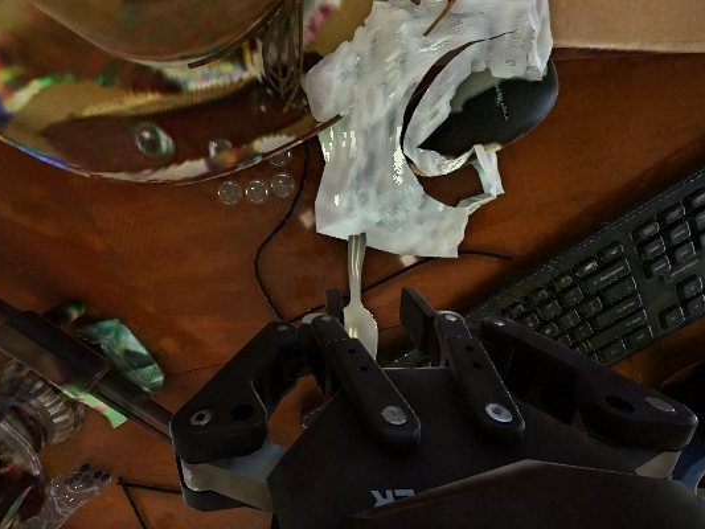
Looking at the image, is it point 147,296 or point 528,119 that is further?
point 147,296

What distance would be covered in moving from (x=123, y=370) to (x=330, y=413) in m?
0.231

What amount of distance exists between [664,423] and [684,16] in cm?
27.9

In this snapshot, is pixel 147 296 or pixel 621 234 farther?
pixel 621 234

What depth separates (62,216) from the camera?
190mm

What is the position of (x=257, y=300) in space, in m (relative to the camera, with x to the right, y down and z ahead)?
(-0.082, 0.030, 0.232)

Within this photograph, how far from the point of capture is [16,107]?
142 millimetres

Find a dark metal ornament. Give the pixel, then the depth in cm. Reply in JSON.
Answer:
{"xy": [24, 396], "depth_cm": 20.1}

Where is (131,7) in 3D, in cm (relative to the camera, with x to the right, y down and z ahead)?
(-8.9, -10.3, 10.5)

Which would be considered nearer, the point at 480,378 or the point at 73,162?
the point at 480,378

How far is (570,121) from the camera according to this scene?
0.226m

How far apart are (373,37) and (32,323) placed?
28.1 cm

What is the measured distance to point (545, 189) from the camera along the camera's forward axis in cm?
23.9

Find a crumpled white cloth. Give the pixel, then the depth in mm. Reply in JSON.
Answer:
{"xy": [361, 150], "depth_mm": 185}

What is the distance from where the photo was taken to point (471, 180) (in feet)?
0.748

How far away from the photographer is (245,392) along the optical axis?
79mm

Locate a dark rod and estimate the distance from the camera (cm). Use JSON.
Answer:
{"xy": [24, 344], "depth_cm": 16.0}

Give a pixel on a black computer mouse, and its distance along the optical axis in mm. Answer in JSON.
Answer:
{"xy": [487, 105], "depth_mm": 181}

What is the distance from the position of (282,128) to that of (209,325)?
167 mm

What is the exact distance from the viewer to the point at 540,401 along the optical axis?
0.110 meters

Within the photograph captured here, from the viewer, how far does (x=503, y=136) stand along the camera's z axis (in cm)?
19.1
